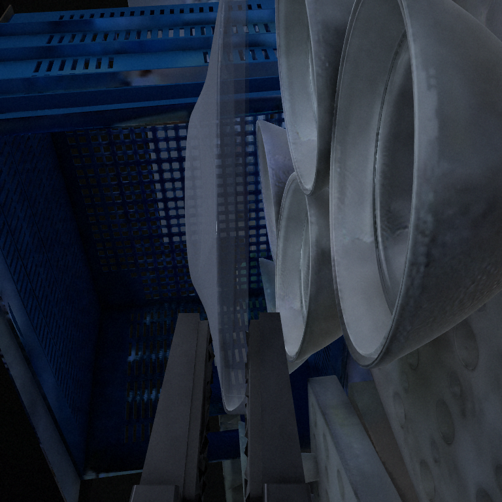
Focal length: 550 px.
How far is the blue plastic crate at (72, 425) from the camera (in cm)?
80.1
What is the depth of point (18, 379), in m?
0.648
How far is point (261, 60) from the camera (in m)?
0.602
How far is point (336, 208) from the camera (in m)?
0.229
